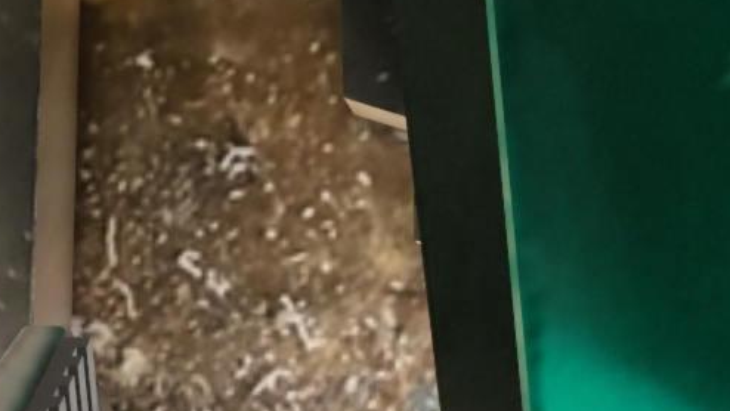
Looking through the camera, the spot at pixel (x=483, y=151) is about 0.44 m away.
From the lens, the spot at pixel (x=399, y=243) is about 0.59 m away.
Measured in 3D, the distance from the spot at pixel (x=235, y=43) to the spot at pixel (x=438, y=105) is 0.18 m.
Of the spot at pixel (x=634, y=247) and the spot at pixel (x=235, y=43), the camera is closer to the spot at pixel (x=634, y=247).
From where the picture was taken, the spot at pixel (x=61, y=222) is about 0.58 m away.
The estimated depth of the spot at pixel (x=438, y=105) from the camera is 0.44 m.
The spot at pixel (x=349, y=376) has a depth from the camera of 0.59 m.
